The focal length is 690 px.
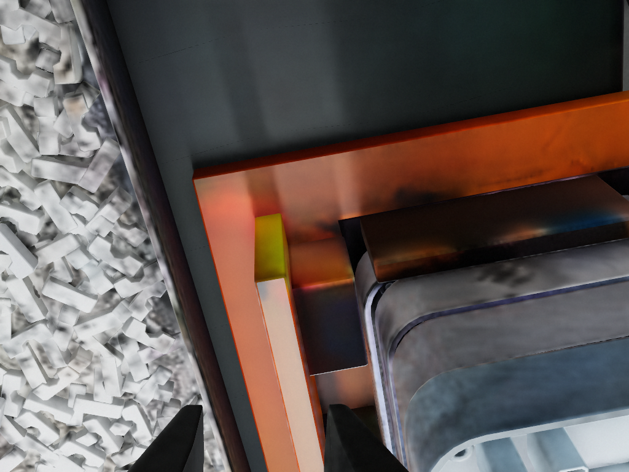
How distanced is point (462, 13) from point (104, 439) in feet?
0.63

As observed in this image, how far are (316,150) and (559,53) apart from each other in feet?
0.28

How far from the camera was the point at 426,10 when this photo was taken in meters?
0.21

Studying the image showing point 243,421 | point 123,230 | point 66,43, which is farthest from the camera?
point 243,421

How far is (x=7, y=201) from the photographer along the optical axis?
21.2 cm

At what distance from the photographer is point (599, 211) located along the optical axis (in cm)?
20.9

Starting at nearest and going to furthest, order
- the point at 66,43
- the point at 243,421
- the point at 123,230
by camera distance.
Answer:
the point at 66,43 < the point at 123,230 < the point at 243,421

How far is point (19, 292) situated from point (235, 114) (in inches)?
3.55

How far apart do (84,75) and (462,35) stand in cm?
11.6

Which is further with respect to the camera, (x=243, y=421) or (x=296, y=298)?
(x=243, y=421)

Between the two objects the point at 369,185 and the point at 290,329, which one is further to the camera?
the point at 369,185

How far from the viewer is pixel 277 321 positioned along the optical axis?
197mm

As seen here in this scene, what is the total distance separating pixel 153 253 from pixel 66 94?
0.06 metres

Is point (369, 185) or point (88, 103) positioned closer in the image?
point (88, 103)

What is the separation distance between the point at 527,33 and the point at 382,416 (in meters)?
0.14

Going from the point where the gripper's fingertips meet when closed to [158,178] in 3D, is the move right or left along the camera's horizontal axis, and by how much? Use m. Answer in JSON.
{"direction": "left", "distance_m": 0.043}

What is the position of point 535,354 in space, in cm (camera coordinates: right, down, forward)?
(5.3, 2.8, 16.5)

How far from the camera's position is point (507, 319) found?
0.18 meters

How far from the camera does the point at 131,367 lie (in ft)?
0.79

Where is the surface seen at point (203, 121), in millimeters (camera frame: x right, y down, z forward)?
(-36, -37, 225)

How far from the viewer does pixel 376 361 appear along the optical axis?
0.23 m

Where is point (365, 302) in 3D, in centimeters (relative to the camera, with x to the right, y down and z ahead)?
(1.6, 2.1, 21.7)

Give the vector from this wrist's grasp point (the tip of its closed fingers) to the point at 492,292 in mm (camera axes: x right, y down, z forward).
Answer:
(58, -17, 78)

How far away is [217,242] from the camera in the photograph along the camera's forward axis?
0.767ft

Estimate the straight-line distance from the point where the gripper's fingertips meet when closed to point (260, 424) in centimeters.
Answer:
15.8

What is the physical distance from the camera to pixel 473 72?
8.85 inches

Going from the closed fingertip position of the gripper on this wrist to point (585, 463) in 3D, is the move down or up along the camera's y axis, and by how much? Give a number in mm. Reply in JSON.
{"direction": "down", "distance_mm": 19}
